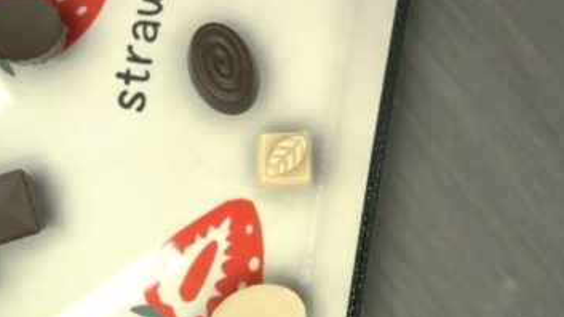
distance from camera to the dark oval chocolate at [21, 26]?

254 millimeters.

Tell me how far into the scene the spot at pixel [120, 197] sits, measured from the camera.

265 millimeters.

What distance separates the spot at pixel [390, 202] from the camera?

274 millimeters.

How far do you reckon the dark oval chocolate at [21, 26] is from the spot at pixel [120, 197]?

78 millimeters.

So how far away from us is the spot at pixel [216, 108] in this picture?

267 millimeters.

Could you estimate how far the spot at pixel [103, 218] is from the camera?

264 millimeters.

